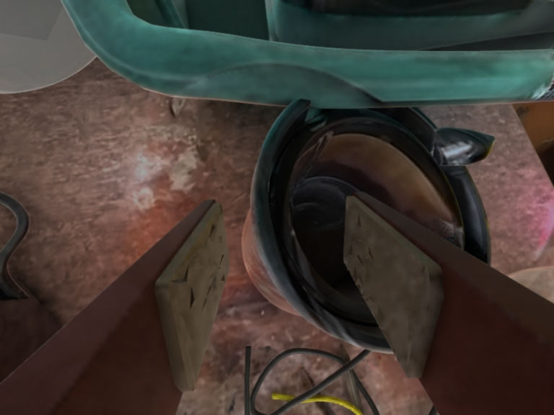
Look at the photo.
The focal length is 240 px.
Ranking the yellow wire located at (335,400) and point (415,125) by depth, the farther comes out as the yellow wire located at (335,400).
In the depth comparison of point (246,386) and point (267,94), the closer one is point (267,94).
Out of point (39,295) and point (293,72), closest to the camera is point (293,72).
